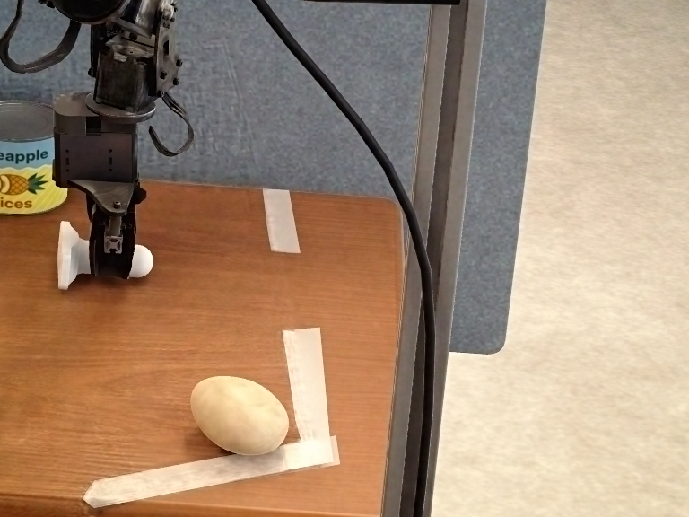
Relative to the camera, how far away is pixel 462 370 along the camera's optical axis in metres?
2.601

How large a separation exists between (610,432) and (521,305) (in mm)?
315

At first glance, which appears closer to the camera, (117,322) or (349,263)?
(117,322)

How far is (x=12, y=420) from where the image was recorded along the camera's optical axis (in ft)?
3.729

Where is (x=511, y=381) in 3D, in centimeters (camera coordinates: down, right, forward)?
(14.5, 19.9, 258.6)

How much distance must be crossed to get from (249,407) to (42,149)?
1.014 feet

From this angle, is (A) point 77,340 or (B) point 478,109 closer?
(A) point 77,340

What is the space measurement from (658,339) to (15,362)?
162.2 centimetres

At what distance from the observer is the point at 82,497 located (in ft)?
3.530

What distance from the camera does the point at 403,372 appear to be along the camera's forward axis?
0.825 m

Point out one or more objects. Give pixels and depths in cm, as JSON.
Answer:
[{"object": "beige potato", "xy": [226, 421], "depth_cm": 110.5}]

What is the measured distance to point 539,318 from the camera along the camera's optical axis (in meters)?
2.739

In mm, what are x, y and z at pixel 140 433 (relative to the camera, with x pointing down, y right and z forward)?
(91, -106, 1135)

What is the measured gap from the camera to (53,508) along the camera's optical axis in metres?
1.073

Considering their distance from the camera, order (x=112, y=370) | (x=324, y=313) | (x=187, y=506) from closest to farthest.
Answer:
(x=187, y=506), (x=112, y=370), (x=324, y=313)

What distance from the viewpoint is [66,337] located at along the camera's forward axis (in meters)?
1.223

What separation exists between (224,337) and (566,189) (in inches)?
75.33

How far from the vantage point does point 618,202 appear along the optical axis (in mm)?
3080
